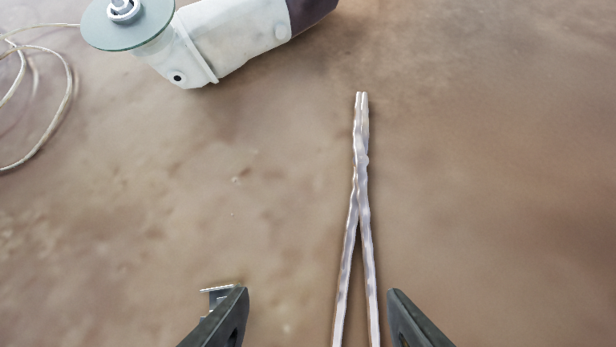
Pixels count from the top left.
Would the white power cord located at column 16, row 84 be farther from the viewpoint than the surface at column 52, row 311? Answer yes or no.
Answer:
Yes
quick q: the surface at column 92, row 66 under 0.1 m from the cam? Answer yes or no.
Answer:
No
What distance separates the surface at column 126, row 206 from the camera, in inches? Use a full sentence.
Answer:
The surface at column 126, row 206 appears at a camera distance of 8.7 in.
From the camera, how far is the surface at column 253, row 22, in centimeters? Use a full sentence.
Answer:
The distance from the camera to the surface at column 253, row 22 is 21.9 cm.
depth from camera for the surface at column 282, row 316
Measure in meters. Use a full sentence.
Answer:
The surface at column 282, row 316 lies at roughly 0.182 m from the camera.
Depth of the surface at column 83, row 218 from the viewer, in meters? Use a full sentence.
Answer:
The z-distance from the camera to the surface at column 83, row 218 is 0.218 m.
